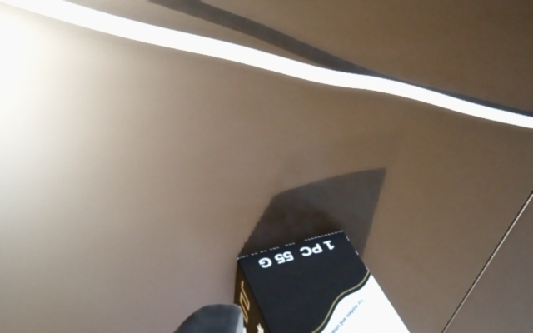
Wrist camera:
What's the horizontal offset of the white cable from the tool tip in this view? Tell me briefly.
Best guess: 3.1 cm to the left.
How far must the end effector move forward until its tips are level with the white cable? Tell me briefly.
Approx. 6.1 cm.
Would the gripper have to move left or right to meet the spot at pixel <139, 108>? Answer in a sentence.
For the spot at pixel <139, 108>, it's left.
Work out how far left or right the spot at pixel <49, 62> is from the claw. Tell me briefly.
About 5.8 cm to the left.
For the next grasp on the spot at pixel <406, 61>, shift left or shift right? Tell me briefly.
Right, no doubt.
